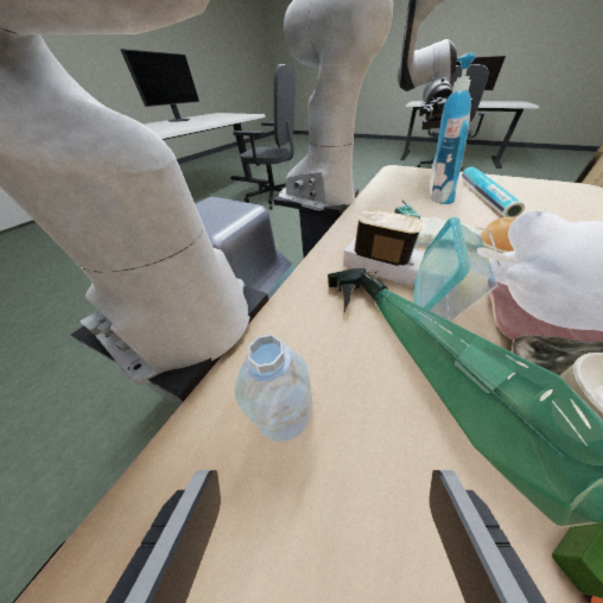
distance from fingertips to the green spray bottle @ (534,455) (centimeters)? I estimate 16.5cm.
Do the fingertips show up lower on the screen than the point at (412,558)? No.
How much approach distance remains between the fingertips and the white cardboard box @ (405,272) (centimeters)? The white cardboard box @ (405,272) is 28.7cm ahead.
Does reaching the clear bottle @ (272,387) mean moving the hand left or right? Confirmed: left.
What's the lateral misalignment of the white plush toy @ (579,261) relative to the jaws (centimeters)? 25.2cm right, approximately.
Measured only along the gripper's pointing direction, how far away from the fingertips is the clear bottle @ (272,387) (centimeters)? About 5.9cm along the axis.
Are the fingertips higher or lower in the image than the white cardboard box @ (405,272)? In the image, the fingertips appear lower than the white cardboard box @ (405,272).
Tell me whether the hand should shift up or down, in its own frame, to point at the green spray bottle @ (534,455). Move the gripper down.
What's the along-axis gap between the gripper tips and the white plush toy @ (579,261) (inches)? 5.6in ahead.
